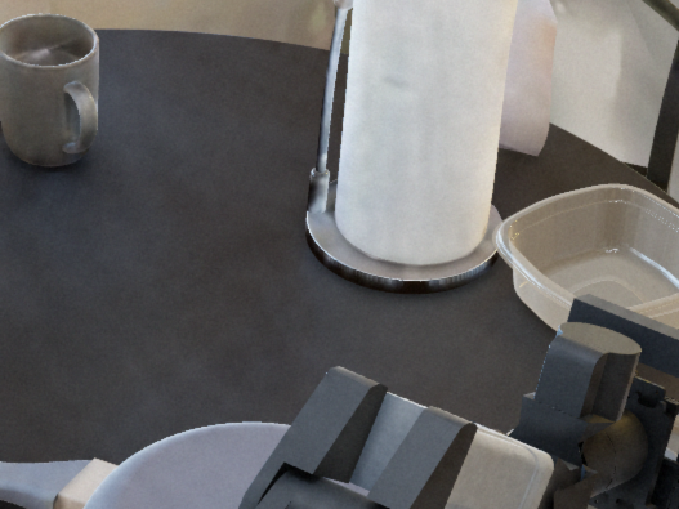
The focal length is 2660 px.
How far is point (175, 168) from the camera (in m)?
2.30
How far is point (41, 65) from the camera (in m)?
2.29
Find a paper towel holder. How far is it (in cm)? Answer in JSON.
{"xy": [396, 277], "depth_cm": 218.2}
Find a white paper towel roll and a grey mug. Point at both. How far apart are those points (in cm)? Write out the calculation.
White paper towel roll: at (406, 159), depth: about 213.0 cm
Grey mug: at (45, 71), depth: about 220.5 cm
Gap in the image plane: about 31.7 cm
Depth gap = 220.5 - 213.0 = 7.5 cm
Straight-line distance = sqrt(gap in the image plane^2 + depth gap^2) = sqrt(31.7^2 + 7.5^2) = 32.6 cm
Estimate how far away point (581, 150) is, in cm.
240.2
